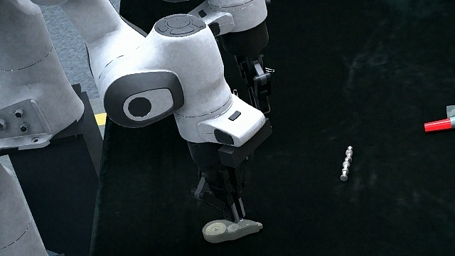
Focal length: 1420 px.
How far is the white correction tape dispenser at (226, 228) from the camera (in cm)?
215.4
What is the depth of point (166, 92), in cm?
195.6
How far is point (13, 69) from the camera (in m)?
2.45
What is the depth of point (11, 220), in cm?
202.2
